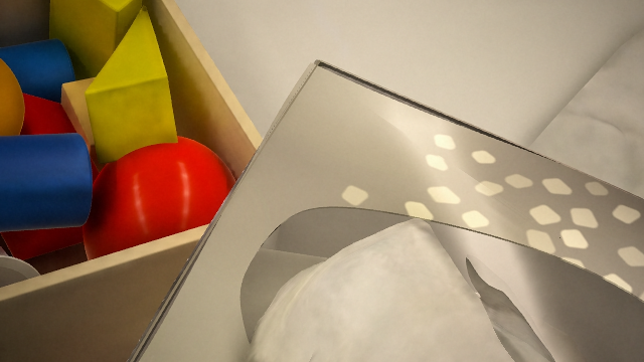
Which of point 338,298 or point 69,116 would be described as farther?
point 69,116

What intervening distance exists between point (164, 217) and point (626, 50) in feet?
0.764

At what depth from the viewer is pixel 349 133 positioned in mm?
299

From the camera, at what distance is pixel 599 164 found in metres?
0.549

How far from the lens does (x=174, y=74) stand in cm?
49.6

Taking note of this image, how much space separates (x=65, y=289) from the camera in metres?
0.412

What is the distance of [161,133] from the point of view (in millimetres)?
456

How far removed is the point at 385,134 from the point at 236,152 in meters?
0.169

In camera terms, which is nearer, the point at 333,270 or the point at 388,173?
the point at 333,270

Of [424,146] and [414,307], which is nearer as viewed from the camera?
[414,307]

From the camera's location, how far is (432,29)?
59.3cm

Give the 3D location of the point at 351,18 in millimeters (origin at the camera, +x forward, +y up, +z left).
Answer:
(589, 65, -12)

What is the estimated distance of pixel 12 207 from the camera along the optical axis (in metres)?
0.428

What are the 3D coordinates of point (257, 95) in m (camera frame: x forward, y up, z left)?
(0.554, 0.032, 0.024)

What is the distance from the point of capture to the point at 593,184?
0.995 ft

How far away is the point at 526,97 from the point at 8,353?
0.244 m

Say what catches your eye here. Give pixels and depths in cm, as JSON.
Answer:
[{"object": "yellow block", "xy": [139, 74], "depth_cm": 45.1}]
